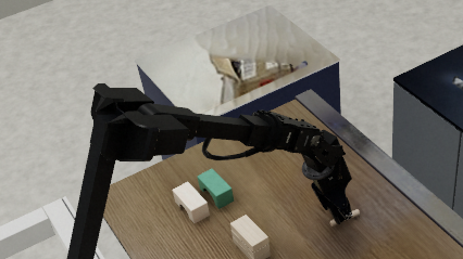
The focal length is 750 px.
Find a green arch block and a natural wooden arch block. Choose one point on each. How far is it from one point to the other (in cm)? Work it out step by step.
Green arch block: pixel (219, 189), depth ≈ 114.1 cm
Natural wooden arch block: pixel (199, 210), depth ≈ 112.3 cm
Gap in the image plane ≈ 4.3 cm
Depth gap = 114.1 − 112.3 = 1.8 cm
Straight-line distance = √(gap in the image plane² + depth gap²) = √(4.3² + 1.8²) = 4.7 cm
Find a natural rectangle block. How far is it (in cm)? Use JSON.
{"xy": [251, 233], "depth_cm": 105.2}
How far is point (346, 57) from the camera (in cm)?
269.8
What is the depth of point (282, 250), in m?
1.081
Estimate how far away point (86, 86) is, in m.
2.699
